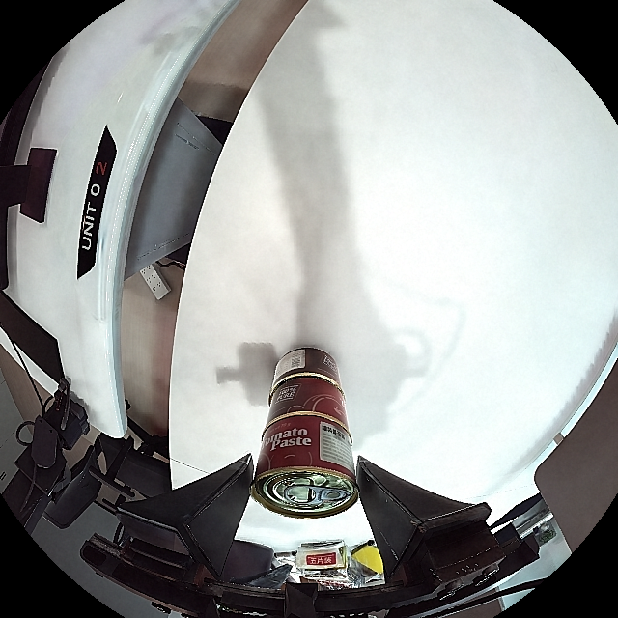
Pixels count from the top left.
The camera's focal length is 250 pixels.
### Report the depth value at the red can located at (294, 478). Use centimetres. Roughly is fine.
10cm.

### Say the depth of the spot at pixel (61, 378). Use centimetres. Roughly is fine.
21cm.

### Okay, the spot at pixel (160, 202) versus the power strip located at (159, 282): which one's closer to the camera?
The spot at pixel (160, 202).

### Less than 79cm between the lens and the spot at pixel (148, 178)? Reply YES or NO.
YES.

### What is the distance between the camera and the spot at pixel (189, 515), in centimetres? Roughly is fine.
5cm.

### Report the depth value at the spot at pixel (331, 428). Use centimetres. Roughly is fine.
12cm.

### i need the depth for the spot at pixel (314, 350)
Use centimetres. Roughly is fine.
19cm.

### Quick one: depth of the spot at pixel (159, 187), in centimetres? Roughly is fine.
38cm.

